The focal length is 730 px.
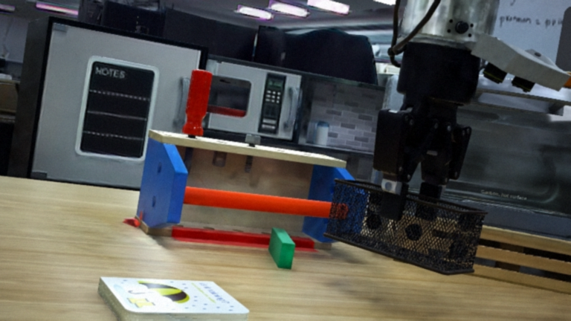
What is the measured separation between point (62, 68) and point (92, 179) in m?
0.208

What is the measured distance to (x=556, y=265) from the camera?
0.935 m

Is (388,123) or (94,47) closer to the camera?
(388,123)

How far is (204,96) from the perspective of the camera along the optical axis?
0.880 metres

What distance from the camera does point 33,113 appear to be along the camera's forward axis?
1.330 m

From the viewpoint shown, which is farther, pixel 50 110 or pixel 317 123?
pixel 317 123

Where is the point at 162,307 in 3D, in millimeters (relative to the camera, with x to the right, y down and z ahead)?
(-92, 110, 544)

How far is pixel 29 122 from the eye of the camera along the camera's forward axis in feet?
4.457

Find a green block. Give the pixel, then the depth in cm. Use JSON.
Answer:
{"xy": [276, 248], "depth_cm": 83.1}

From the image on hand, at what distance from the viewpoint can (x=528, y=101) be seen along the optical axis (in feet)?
3.143

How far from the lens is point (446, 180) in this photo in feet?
2.448

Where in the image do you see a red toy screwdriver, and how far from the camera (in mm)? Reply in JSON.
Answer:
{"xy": [192, 125], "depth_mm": 880}

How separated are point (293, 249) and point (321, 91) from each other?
1.065 m

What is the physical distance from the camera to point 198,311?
548 millimetres

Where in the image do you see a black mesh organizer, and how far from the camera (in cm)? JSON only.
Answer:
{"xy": [470, 218], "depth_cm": 68.2}

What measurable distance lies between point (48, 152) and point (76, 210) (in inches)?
16.42

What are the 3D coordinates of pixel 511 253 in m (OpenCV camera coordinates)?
(0.291, 0.119, 0.941)

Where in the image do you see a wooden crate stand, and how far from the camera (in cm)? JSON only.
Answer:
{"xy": [496, 244], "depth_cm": 120.7}

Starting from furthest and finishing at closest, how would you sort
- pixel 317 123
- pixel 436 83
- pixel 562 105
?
pixel 317 123 → pixel 562 105 → pixel 436 83

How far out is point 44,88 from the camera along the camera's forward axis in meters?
1.297

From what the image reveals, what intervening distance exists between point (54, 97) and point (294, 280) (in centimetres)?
73.1
